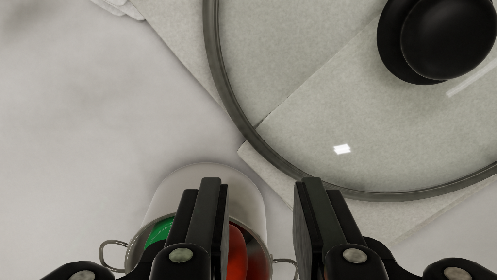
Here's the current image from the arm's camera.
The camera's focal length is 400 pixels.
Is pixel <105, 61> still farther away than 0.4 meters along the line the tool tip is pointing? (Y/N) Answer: N
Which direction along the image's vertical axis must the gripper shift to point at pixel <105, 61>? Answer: up
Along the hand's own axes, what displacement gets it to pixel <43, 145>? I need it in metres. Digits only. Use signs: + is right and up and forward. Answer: -0.149, -0.032, 0.150
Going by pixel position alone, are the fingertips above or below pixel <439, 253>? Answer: above
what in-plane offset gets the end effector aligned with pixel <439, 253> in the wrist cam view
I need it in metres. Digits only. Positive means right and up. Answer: 0.149, -0.127
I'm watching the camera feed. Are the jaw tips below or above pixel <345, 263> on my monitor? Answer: above
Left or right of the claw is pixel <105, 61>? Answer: left
